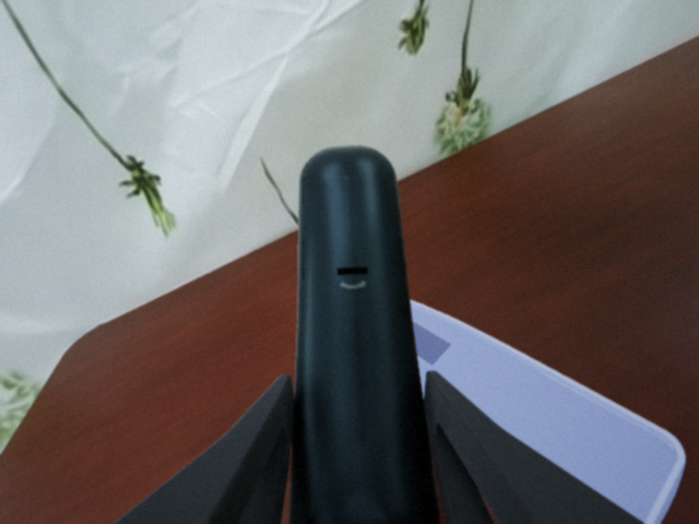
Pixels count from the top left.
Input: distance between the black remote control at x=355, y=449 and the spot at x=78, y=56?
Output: Roughly 328 mm.
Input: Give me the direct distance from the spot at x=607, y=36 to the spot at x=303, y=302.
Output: Roughly 489 mm.
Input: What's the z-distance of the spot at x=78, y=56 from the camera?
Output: Roughly 249 mm.
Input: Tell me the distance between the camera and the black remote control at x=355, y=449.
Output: Roughly 93 mm.
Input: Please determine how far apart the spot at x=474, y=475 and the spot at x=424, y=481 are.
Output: Roughly 31 mm.
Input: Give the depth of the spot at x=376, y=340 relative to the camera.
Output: Roughly 108 mm.
